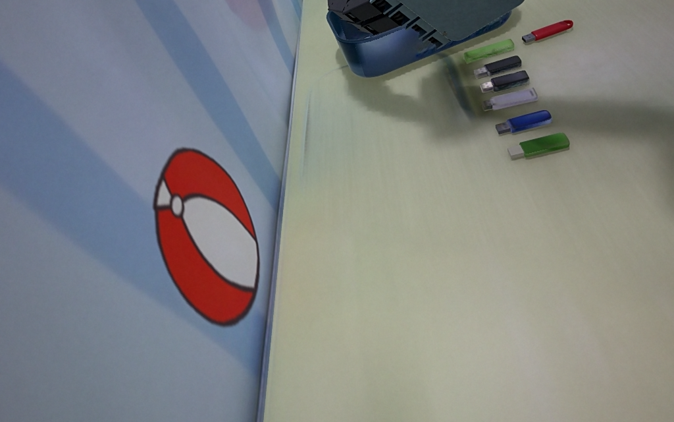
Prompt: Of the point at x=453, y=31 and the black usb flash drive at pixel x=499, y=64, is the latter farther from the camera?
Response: yes

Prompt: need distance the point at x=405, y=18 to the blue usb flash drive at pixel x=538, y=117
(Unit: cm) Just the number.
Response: 17.2

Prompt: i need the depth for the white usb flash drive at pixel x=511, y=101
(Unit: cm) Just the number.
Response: 45.5

